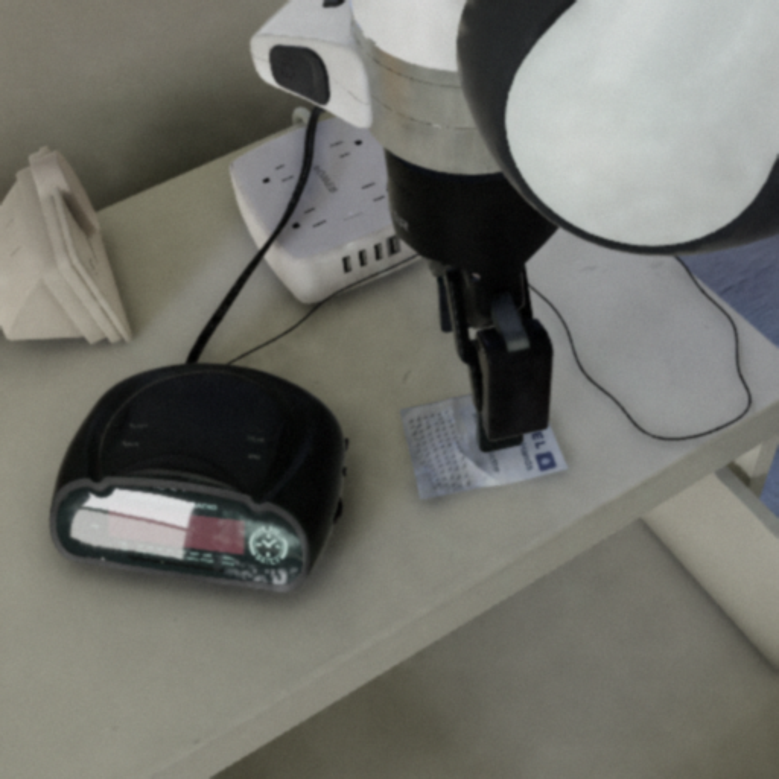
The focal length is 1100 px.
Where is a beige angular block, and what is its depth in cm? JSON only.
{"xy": [87, 300], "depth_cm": 60.3}
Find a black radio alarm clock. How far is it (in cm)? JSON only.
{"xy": [197, 478], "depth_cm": 50.9}
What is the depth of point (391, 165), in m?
0.429
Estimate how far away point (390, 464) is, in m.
0.567
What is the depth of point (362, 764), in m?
0.656
